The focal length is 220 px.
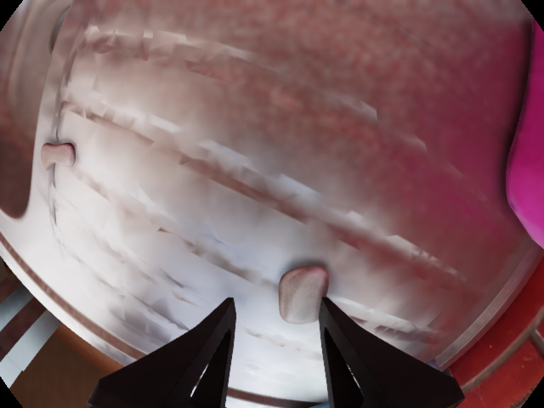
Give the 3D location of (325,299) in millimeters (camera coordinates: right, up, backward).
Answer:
(25, -44, -94)

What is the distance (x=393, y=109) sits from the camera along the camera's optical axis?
71mm

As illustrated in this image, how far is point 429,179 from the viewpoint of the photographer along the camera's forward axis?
80 millimetres

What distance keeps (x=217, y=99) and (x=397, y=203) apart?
0.274ft

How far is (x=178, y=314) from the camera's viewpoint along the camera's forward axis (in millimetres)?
116

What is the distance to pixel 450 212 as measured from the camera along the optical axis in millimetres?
84

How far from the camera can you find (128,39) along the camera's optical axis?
0.07 m

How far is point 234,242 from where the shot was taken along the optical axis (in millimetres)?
94

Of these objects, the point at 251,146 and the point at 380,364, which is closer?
the point at 380,364

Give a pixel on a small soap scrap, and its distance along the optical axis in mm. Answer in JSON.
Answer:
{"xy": [293, 295], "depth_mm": 97}

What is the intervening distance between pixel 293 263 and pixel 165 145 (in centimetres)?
7.5

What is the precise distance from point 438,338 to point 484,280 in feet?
0.20

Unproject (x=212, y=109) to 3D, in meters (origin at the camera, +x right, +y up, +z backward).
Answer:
(-0.022, 0.035, -0.076)

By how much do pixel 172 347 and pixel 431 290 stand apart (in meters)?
0.13

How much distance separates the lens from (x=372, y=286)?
0.10m

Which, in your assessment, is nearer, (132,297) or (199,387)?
(199,387)

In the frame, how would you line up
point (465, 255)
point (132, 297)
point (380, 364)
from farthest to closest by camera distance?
point (132, 297) > point (465, 255) > point (380, 364)

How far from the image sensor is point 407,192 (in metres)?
0.08
